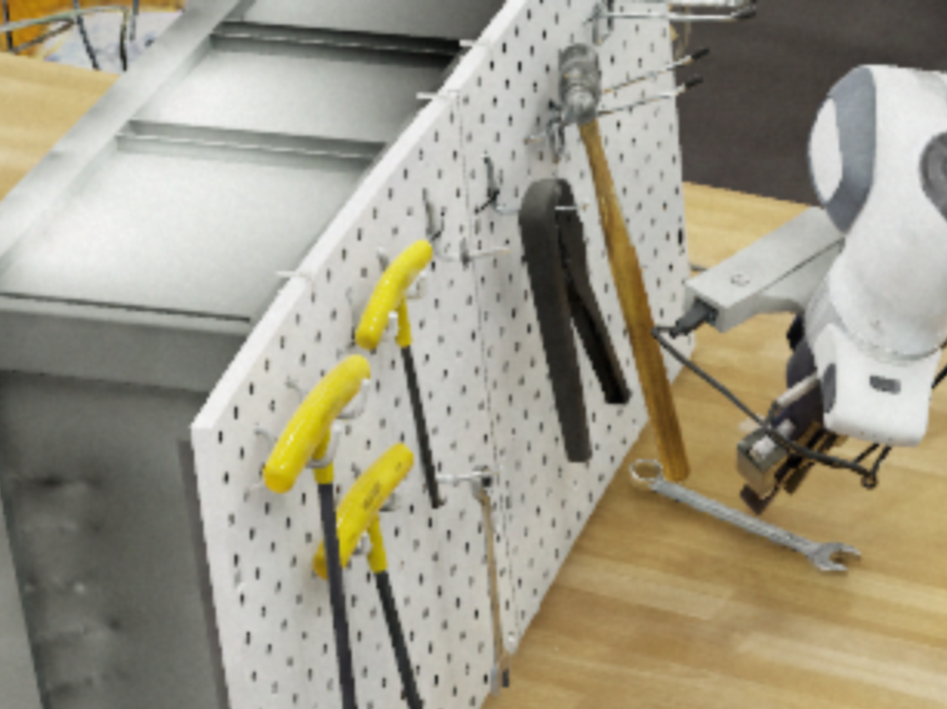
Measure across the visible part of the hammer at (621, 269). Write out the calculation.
Real size ≈ 31.3 cm
Endpoints: (570, 43), (670, 480)
Size in pixels = sqrt((670 - 570)^2 + (480 - 43)^2) = 448 px
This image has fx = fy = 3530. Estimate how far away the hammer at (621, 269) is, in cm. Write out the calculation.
Depth = focal length * real size / size in pixels = 3530 * 31.3 / 448 = 246.6 cm
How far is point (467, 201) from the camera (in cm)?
218.2
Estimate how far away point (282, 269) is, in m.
2.007
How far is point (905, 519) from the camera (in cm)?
247.9
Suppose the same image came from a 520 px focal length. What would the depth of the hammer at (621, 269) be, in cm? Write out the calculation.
Depth = focal length * real size / size in pixels = 520 * 31.3 / 448 = 36.3 cm
